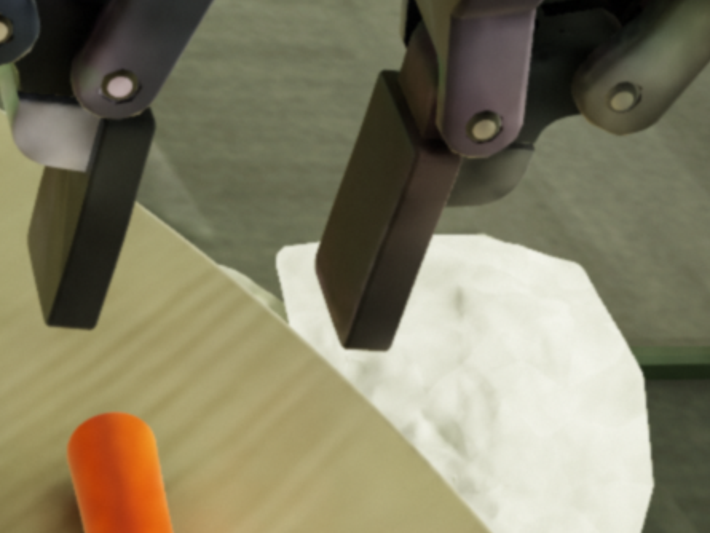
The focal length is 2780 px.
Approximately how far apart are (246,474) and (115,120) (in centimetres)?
22.7

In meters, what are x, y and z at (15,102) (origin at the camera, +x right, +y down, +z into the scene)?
(-0.045, -0.022, 0.368)

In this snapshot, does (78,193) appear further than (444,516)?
No

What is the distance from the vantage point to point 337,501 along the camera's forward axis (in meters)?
0.588

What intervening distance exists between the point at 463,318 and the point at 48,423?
128.1 centimetres

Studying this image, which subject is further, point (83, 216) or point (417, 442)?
point (417, 442)

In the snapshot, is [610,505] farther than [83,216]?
Yes

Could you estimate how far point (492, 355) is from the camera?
6.017ft

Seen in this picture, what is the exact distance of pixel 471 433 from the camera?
5.812 feet

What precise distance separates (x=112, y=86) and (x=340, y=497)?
240 mm

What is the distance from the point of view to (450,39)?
1.218 feet

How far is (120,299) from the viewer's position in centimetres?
63.3

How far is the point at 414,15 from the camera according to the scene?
0.395m

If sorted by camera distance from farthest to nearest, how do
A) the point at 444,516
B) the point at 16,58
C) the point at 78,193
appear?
the point at 444,516 → the point at 78,193 → the point at 16,58

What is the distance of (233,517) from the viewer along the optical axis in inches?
22.60

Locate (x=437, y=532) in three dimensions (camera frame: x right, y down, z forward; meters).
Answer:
(0.018, 0.056, 0.588)

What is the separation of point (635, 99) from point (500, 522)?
135.5cm

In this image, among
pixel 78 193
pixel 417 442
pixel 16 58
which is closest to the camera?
pixel 16 58

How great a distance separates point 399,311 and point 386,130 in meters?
0.027

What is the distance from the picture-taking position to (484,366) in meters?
1.821

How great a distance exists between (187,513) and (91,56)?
0.226 metres

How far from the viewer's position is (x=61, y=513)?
22.07 inches

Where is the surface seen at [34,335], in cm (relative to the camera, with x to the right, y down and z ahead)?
(-7.0, 1.5, 61.1)
